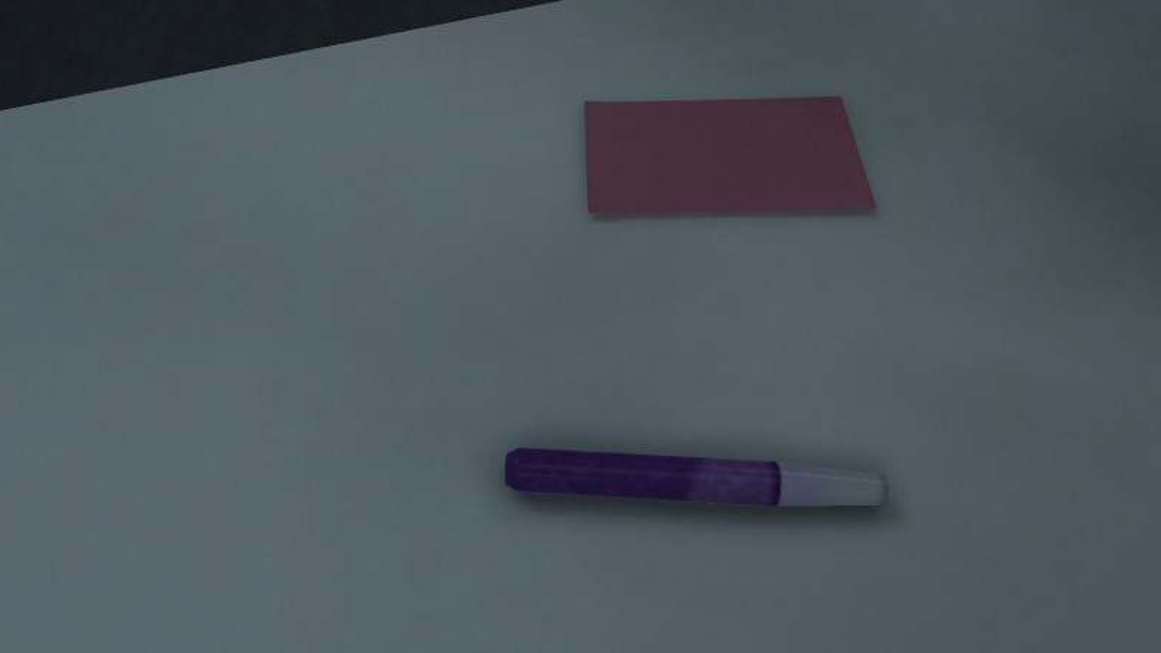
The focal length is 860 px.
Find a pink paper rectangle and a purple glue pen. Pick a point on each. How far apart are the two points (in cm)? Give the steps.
Pink paper rectangle: at (698, 148), depth ≈ 39.8 cm
Purple glue pen: at (590, 469), depth ≈ 29.1 cm
Gap across the image ≈ 14.5 cm
Depth gap = 39.8 − 29.1 = 10.7 cm
Distance = √(gap across the image² + depth gap²) = √(14.5² + 10.7²) = 18.0 cm
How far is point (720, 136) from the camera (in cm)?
40.2
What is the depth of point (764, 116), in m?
0.41
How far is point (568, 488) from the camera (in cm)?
29.3
